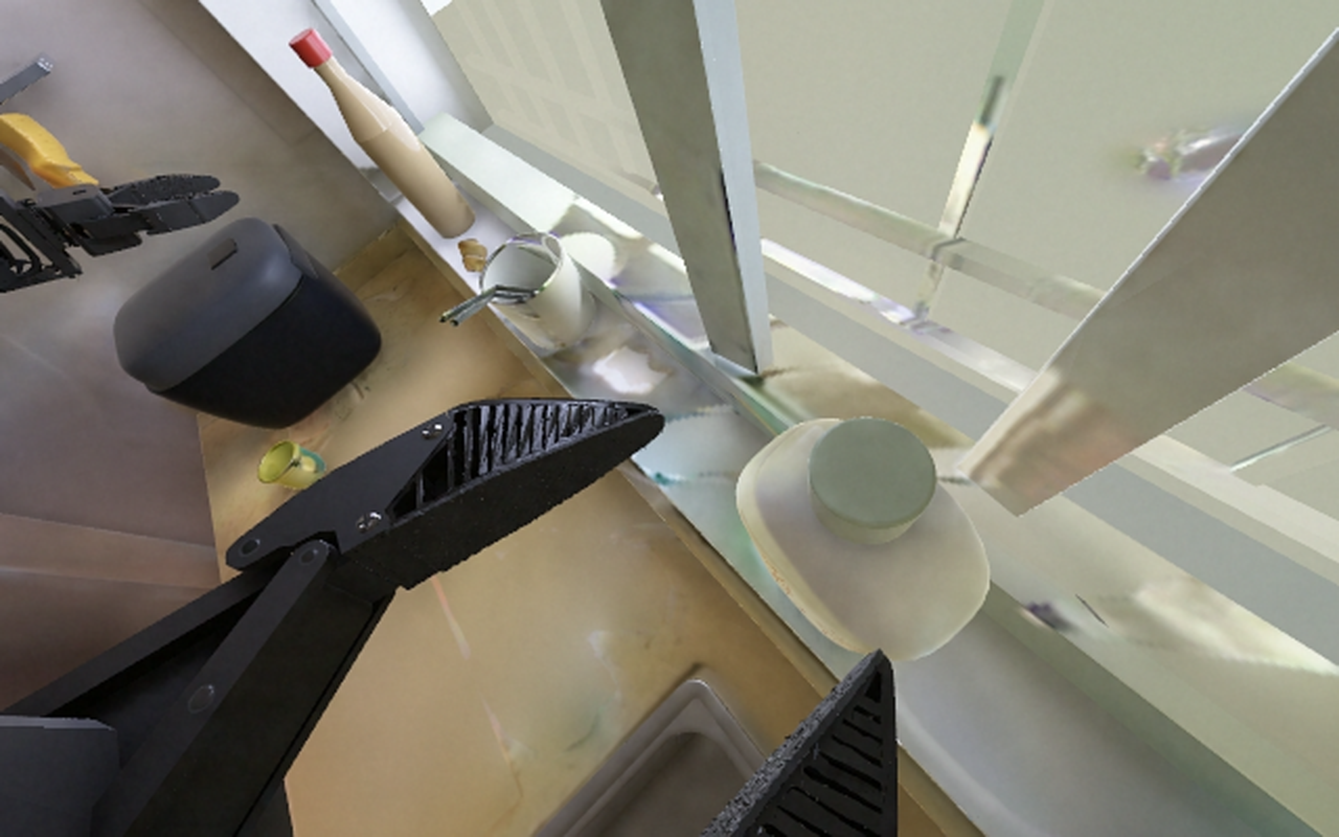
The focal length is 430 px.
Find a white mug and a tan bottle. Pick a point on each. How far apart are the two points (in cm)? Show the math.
White mug: at (557, 304), depth ≈ 42.7 cm
Tan bottle: at (371, 132), depth ≈ 51.5 cm
Offset in the image plane ≈ 33.7 cm
Depth offset = 51.5 - 42.7 = 8.8 cm
Straight-line distance = sqrt(offset in the image plane^2 + depth offset^2) = sqrt(33.7^2 + 8.8^2) = 34.8 cm
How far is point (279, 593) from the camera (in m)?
0.084
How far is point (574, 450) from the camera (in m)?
0.108
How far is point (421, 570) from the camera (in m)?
0.107
